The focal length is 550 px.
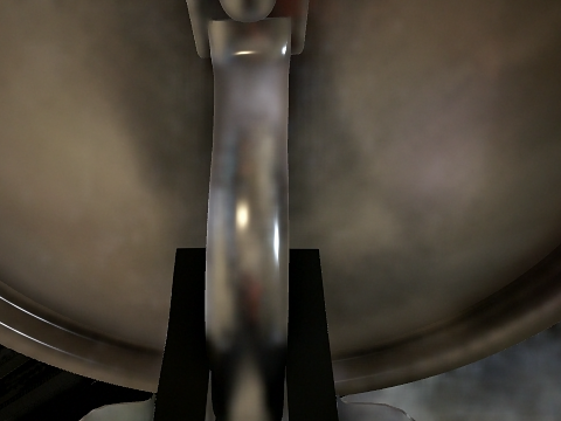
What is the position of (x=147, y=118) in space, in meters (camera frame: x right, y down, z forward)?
(-0.024, -0.016, 0.097)

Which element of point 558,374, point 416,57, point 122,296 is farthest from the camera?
point 558,374

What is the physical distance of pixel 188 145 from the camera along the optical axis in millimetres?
100

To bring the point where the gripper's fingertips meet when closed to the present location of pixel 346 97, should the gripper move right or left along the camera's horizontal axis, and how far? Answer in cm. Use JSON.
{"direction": "right", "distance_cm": 1.7}

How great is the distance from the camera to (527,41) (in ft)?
0.316

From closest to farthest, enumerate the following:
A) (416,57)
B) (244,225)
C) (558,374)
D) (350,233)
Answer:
(244,225) < (416,57) < (350,233) < (558,374)

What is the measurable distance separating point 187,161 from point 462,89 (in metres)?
0.051

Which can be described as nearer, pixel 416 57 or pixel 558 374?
pixel 416 57

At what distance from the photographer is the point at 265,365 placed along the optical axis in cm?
7.7

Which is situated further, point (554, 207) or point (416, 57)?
point (554, 207)

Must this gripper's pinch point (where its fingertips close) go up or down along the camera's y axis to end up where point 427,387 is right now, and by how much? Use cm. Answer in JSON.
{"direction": "down", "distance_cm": 6.0}

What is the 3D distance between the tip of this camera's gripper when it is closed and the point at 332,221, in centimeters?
2.4

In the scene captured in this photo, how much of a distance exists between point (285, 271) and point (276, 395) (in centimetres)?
2.0

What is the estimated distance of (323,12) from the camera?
87 mm

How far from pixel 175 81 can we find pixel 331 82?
0.086 ft

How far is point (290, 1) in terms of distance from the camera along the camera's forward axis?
0.274ft

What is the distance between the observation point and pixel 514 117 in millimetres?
105

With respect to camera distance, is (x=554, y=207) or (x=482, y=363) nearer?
(x=554, y=207)

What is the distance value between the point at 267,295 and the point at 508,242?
84mm

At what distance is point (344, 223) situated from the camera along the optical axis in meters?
0.116

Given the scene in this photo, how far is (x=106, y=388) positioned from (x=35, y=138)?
375mm

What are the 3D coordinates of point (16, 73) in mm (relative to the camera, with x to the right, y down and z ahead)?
(-46, -24, 94)

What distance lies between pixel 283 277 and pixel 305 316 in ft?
0.043

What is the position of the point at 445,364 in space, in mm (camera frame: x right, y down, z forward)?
(50, 47, 172)

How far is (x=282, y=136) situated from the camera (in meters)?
0.079

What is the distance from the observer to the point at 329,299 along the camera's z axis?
0.456 ft

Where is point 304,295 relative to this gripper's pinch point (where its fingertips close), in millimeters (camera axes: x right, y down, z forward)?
(10, 0, -14)
